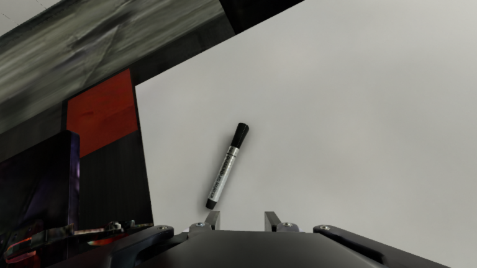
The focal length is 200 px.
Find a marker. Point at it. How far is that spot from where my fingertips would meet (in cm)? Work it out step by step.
Where the fingertips would meet: pixel (242, 225), depth ≈ 15.3 cm
Marker: pixel (227, 164), depth ≈ 30.0 cm
Forward = object depth - fingertip depth = 30.0 - 15.3 = 14.7 cm
Right of the fingertips ≈ -1.9 cm
Down from the fingertips ≈ -2.4 cm
Distance = sqrt(forward^2 + right^2 + down^2) = sqrt(14.7^2 + (-1.9)^2 + (-2.4)^2) = 15.0 cm
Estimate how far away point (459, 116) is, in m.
0.258
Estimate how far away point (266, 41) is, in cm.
39.2
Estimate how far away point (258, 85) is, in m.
0.358
